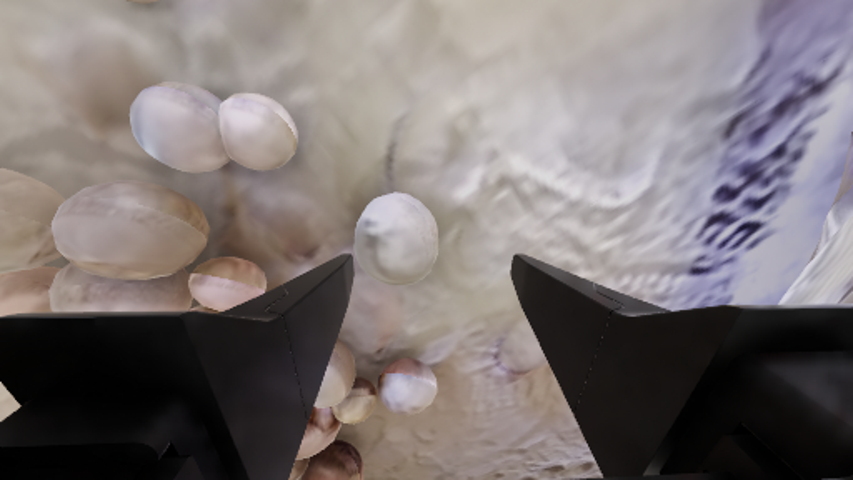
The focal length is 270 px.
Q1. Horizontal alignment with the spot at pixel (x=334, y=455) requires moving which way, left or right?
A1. left

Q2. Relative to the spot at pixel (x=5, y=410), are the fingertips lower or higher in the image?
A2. higher

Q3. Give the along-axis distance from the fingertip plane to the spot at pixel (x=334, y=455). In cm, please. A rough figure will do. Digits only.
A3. 3

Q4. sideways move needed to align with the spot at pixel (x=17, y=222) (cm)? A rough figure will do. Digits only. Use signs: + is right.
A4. -17

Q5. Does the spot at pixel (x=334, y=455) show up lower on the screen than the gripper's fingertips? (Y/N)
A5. Y

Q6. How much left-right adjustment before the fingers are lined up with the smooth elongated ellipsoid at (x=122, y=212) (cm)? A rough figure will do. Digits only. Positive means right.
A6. -13

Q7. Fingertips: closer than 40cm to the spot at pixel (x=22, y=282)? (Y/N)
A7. Y

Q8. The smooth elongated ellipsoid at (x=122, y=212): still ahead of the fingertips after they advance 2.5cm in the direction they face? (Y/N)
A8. N

